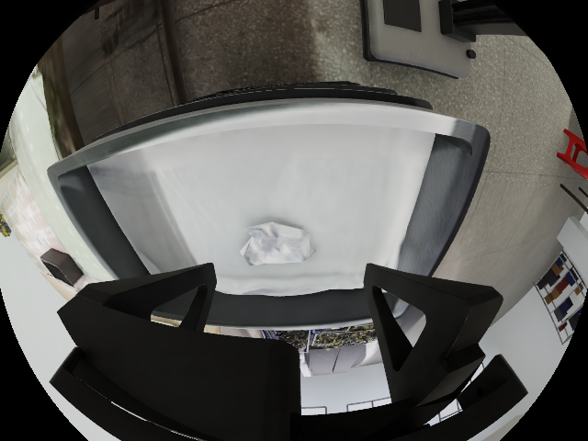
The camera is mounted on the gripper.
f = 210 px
1. Am I right that the surface at (x=291, y=47) is closer to the camera than the crumpled white sheet near (x=277, y=250), or not?
No.
2. How far does the camera sit from the surface at (x=305, y=51)? Tell me briefly.
The surface at (x=305, y=51) sits about 26.1 in away.
3. Give me the direct distance from the dark bin near (x=68, y=267) to the crumpled white sheet near (x=277, y=250). Tell me briefly.
Estimated: 28.1 in.
4. What's the camera depth reading for the dark bin near (x=68, y=267)? Tell me briefly.
Around 14.5 in.
5. Which one is less deep in the scene, the surface at (x=434, y=115) or the surface at (x=476, y=315)? Tell me briefly.
The surface at (x=476, y=315), I think.
6. The surface at (x=221, y=309) — depth? Tell me briefly.
The camera is 12.0 in from the surface at (x=221, y=309).
7. From the surface at (x=434, y=115), how far is the surface at (x=221, y=309)? Tell me briefly.
Roughly 14.2 in.
